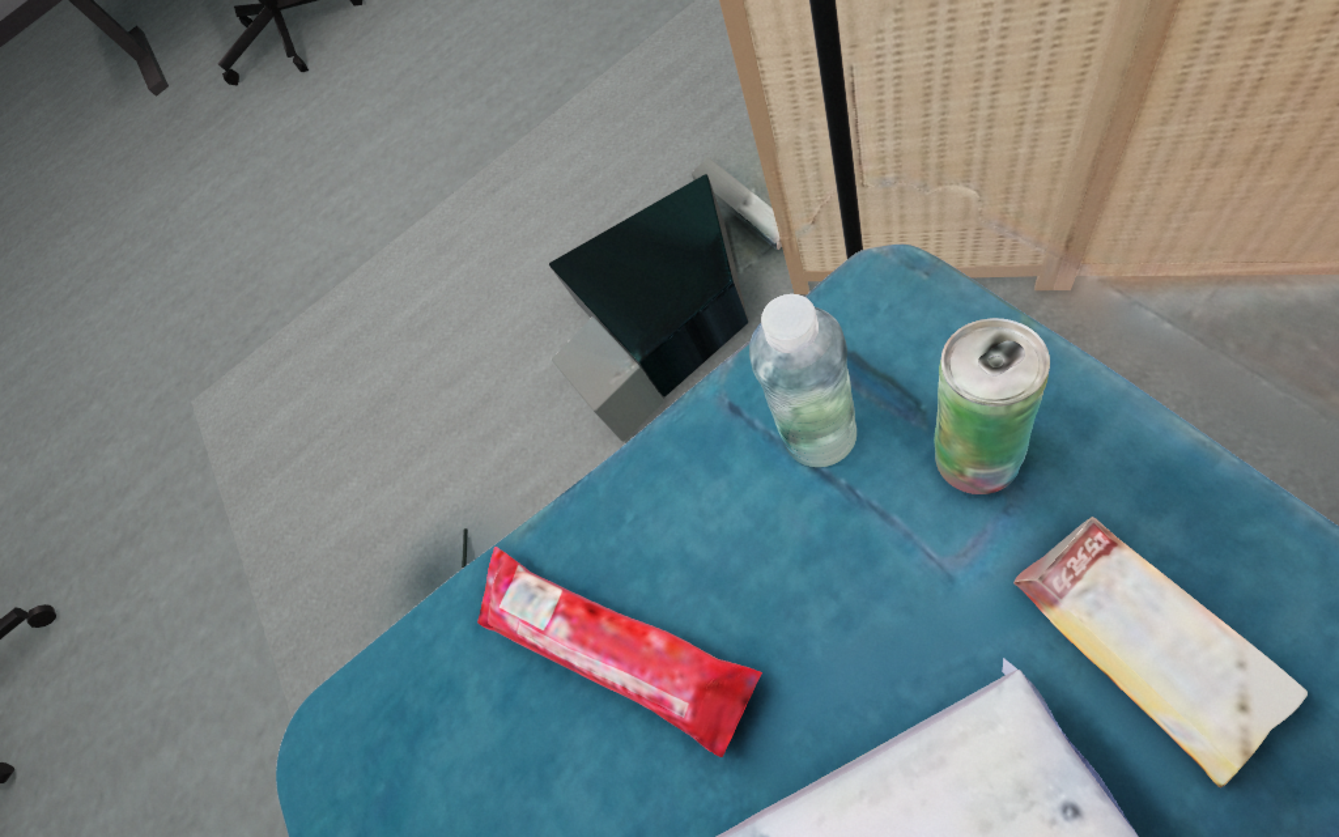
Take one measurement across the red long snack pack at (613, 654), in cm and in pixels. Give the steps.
True span ≈ 20.9 cm
Endpoints: (485, 593), (742, 715)
Span in pixels = sqrt((742 - 485)^2 + (715 - 593)^2) = 284 px
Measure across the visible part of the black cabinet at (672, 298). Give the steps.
True span ≈ 36.8 cm
Endpoints: (627, 218), (707, 358)
Span in pixels = sqrt((707 - 627)^2 + (358 - 218)^2) = 161 px
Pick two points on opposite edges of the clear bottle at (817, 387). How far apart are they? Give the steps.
True span ≈ 5.5 cm
Endpoints: (767, 403), (849, 377)
Span in pixels = sqrt((849 - 767)^2 + (403 - 377)^2) = 86 px
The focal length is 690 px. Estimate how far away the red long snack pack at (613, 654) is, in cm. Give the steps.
Distance = focal length * true span / span in pixels = 690 * 20.9 / 284 = 50.8 cm
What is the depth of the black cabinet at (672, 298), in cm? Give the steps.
Distance = focal length * true span / span in pixels = 690 * 36.8 / 161 = 157.7 cm
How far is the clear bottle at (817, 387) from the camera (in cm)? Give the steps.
Distance = focal length * true span / span in pixels = 690 * 5.5 / 86 = 44.1 cm
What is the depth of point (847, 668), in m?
0.467
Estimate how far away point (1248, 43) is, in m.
0.845
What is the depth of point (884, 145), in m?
1.101
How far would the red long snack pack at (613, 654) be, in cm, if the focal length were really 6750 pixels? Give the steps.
Distance = focal length * true span / span in pixels = 6750 * 20.9 / 284 = 496.7 cm
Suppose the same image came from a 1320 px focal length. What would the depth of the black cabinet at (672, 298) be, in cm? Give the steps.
Distance = focal length * true span / span in pixels = 1320 * 36.8 / 161 = 301.7 cm
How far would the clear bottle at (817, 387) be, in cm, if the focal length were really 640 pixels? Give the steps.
Distance = focal length * true span / span in pixels = 640 * 5.5 / 86 = 40.9 cm
